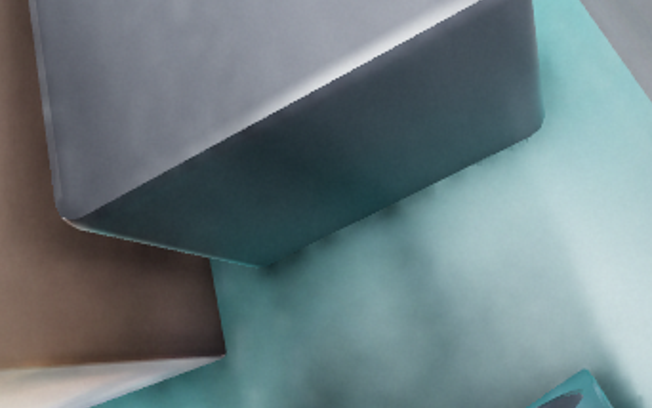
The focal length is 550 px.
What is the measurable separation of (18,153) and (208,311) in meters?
0.087

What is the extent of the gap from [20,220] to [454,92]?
11.5 centimetres

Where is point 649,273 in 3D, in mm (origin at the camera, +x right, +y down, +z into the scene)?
(96, 20, 161)

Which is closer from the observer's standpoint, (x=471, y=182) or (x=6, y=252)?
(x=6, y=252)

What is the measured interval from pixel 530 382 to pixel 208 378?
11.2 cm

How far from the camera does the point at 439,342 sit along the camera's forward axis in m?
0.181

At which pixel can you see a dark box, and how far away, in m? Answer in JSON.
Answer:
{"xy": [197, 29], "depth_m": 0.128}

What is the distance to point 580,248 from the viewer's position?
0.170 metres

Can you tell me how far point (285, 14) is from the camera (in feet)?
0.390

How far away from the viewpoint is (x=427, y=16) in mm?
106

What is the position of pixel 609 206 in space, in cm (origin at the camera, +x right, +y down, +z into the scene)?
(8.9, 0.1, 16.9)

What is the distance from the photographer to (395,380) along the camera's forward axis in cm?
18.5

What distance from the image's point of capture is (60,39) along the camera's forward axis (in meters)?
0.146

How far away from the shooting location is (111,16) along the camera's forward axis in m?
0.140

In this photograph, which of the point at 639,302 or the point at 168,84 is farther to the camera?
the point at 639,302

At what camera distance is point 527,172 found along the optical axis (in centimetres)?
18.1

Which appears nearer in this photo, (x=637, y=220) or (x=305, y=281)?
(x=637, y=220)

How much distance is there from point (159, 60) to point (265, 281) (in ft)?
0.339
